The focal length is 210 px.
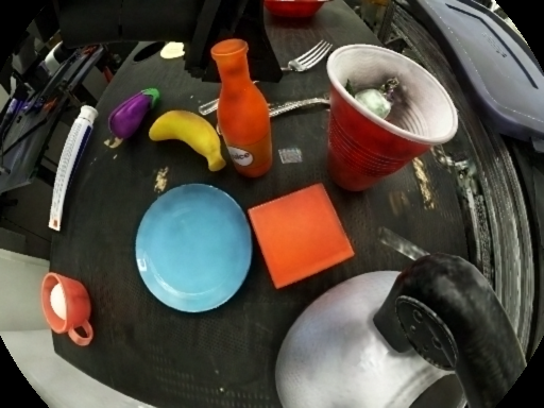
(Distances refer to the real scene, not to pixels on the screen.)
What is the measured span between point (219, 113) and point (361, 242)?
13.9 cm

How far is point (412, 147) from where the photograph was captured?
3.14 inches

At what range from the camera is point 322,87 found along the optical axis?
0.689ft

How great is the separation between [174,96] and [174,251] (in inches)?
7.53

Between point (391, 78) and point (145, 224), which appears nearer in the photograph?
point (391, 78)

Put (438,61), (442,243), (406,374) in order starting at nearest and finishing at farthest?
1. (406,374)
2. (442,243)
3. (438,61)

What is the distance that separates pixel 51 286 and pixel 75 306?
5.0 centimetres

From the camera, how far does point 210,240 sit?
0.498ft

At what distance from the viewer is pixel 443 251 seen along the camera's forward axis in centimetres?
14.5

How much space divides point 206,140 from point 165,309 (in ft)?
0.479

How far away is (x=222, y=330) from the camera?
0.136 m

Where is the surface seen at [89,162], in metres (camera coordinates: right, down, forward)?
(-0.239, -0.055, 0.195)

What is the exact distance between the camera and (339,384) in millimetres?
62

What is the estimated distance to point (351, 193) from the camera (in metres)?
0.167

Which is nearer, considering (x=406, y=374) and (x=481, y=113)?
(x=406, y=374)

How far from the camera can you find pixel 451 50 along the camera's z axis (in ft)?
0.374

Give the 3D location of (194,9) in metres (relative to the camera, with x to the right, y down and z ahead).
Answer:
(-0.053, -0.133, 0.091)
